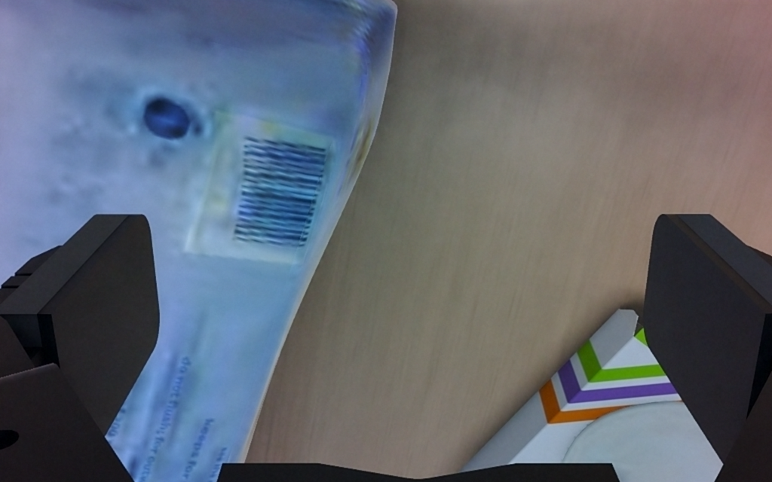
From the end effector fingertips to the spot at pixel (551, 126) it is 7 inches.
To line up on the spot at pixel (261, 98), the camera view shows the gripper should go up.
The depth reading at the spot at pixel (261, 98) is 7 inches.
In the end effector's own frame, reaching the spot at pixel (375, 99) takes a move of 0 inches left, 0 inches up and 4 inches forward.
